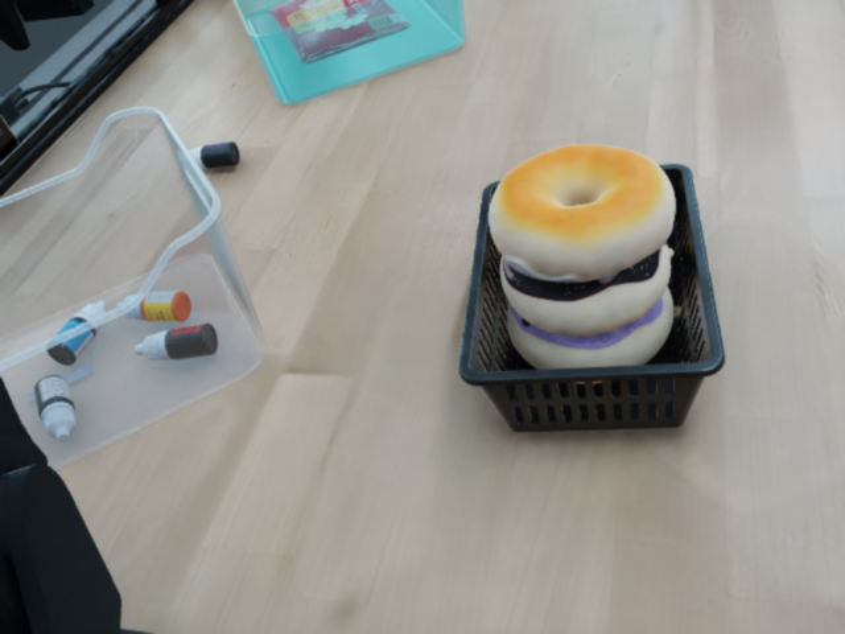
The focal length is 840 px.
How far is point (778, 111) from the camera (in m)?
0.564
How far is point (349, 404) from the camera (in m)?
0.444
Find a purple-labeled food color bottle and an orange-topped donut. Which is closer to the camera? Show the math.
Purple-labeled food color bottle: at (209, 153), depth ~ 65.2 cm
Orange-topped donut: at (596, 196), depth ~ 38.6 cm
Depths: 38.6 < 65.2
Closer: orange-topped donut
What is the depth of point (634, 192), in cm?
36.2
